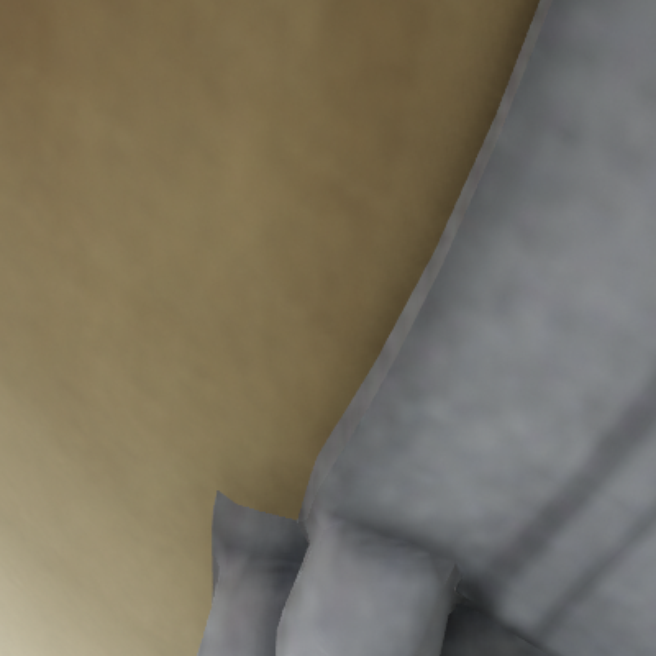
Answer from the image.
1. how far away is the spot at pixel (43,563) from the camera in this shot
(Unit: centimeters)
About 17.9 cm.
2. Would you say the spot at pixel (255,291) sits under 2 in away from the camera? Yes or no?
No
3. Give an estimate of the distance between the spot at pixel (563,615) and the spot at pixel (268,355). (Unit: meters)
Around 0.035 m.
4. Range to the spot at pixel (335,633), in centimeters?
I'd estimate 8.2 cm.
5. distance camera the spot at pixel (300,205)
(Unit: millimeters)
Roughly 91 mm from the viewpoint.
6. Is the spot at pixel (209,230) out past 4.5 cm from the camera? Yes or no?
Yes
